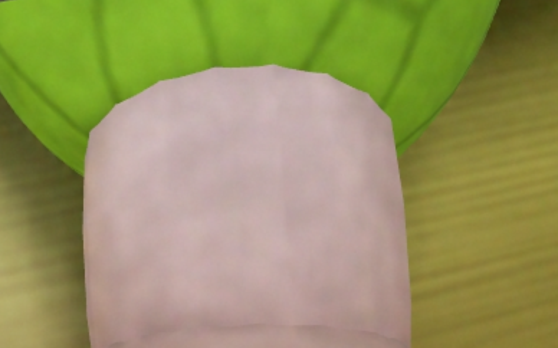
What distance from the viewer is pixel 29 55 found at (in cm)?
16.8

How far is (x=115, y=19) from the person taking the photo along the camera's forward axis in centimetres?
15.9

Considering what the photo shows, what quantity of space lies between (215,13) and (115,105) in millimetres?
21

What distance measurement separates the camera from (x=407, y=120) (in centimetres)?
17.9

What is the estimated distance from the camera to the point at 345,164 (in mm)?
160

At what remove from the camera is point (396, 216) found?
167 mm

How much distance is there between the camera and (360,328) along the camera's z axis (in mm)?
154

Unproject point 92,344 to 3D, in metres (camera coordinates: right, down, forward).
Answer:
(-0.027, 0.025, 0.165)

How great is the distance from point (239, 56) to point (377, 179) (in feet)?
0.087

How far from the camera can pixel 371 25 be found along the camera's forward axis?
16.5 centimetres

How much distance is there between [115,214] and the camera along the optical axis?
159mm

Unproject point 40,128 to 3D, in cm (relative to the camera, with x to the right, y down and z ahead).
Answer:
(-3.8, -0.7, 17.8)

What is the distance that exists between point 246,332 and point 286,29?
4.3 cm

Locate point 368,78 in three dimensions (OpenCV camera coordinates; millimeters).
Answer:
(13, -14, 168)

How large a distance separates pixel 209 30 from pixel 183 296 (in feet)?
0.122

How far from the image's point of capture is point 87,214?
0.548ft

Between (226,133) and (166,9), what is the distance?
19 mm
